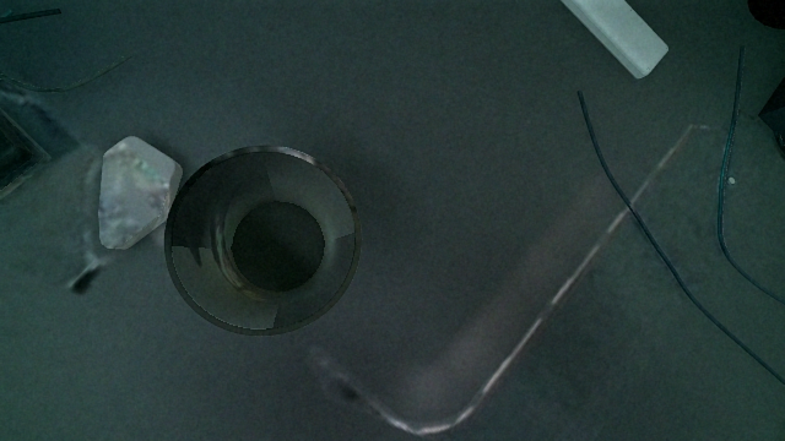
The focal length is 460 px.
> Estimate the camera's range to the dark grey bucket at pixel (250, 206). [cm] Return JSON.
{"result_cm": 61.8}
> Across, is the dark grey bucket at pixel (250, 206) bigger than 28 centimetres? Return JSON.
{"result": false}
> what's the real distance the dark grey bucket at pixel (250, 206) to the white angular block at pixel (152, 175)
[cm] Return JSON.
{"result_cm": 12.4}
